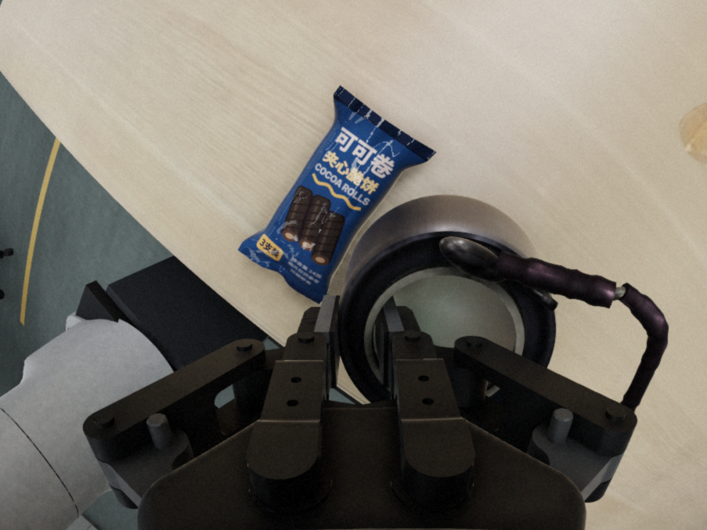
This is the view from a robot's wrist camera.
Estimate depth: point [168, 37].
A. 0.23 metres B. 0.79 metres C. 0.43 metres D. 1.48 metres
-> A.
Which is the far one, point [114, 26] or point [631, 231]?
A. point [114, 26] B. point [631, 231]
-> A.
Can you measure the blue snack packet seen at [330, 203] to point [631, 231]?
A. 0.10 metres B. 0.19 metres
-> B.
